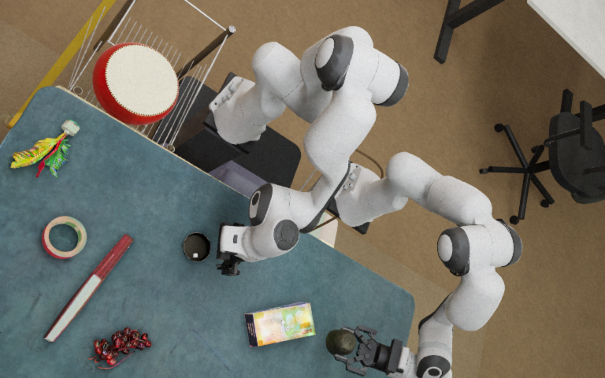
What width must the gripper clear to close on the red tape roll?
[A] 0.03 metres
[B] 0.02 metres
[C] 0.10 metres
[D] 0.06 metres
C
